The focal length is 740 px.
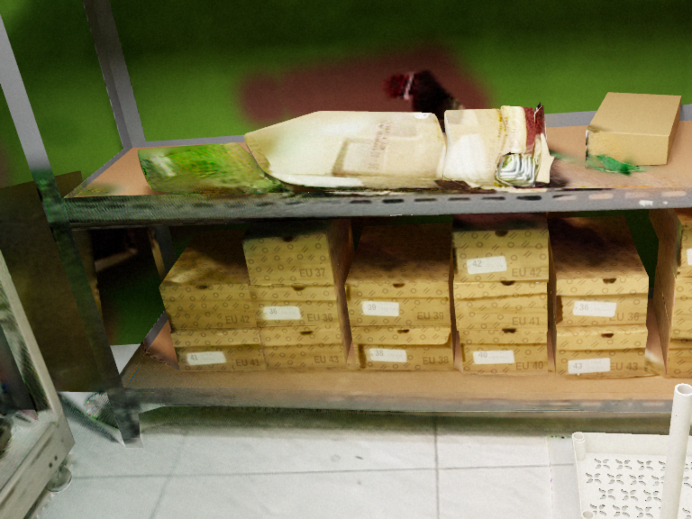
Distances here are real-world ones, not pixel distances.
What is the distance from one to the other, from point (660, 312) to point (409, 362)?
1.582ft

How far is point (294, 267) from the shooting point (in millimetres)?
1350

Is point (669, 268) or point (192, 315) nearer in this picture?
point (669, 268)

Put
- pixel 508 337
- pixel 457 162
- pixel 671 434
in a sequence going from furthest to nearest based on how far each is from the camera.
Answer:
pixel 508 337, pixel 457 162, pixel 671 434

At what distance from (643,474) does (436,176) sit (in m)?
0.62

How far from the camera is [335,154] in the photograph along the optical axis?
116.0 cm

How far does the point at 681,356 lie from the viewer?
1.28 meters

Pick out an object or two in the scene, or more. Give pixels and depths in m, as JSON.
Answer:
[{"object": "shoe box", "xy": [504, 353], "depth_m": 1.337}, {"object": "cream plastic tray", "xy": [656, 452], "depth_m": 1.282}]

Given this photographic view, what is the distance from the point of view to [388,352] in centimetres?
139.7

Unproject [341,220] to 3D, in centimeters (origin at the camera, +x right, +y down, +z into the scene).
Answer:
(-1.0, -7.7, 145.3)

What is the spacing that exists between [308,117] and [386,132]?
12.6 cm

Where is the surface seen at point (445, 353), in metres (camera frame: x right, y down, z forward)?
(0.186, 0.176, 1.382)

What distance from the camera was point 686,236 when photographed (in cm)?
117.9

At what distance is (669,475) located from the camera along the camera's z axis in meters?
0.64

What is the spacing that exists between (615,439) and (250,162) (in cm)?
78.4

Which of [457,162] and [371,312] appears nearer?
[457,162]

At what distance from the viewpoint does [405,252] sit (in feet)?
4.69

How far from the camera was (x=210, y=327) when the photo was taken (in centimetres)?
144.6
